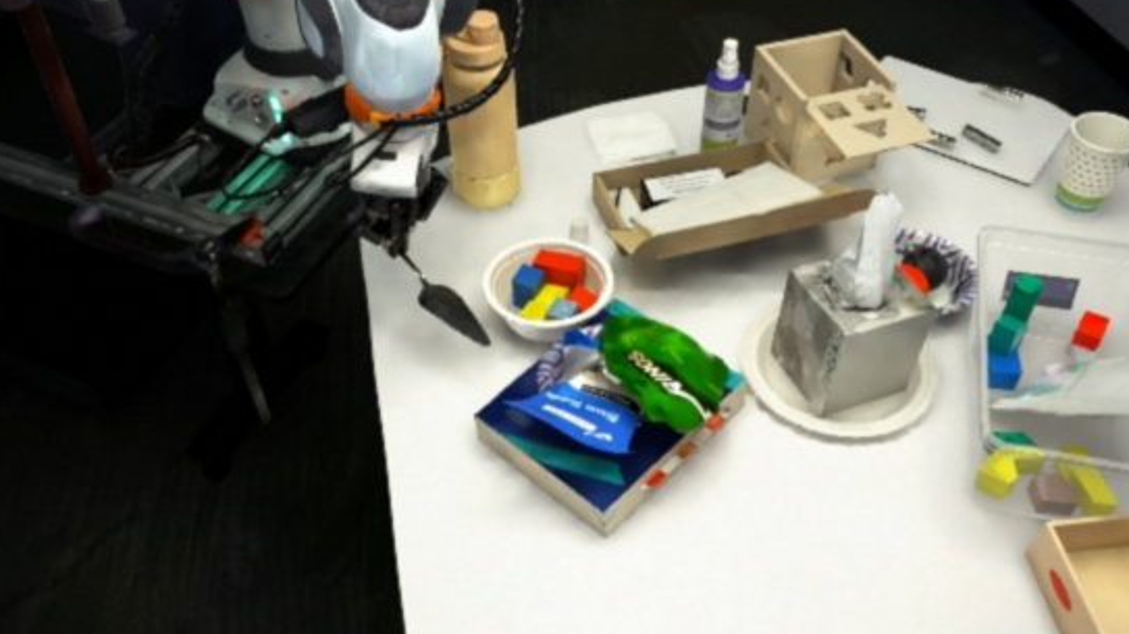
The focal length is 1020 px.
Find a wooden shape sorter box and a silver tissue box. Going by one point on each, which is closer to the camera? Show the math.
Wooden shape sorter box: at (816, 129), depth ≈ 150.8 cm
Silver tissue box: at (832, 368), depth ≈ 108.6 cm
Compare the depths: 108.6 < 150.8
Answer: silver tissue box
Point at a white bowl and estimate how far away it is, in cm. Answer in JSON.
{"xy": [497, 292], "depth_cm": 123.6}
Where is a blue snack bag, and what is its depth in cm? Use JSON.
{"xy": [583, 391], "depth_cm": 103.8}
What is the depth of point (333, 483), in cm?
204.1
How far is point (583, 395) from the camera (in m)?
1.03
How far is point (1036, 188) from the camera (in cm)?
142.4
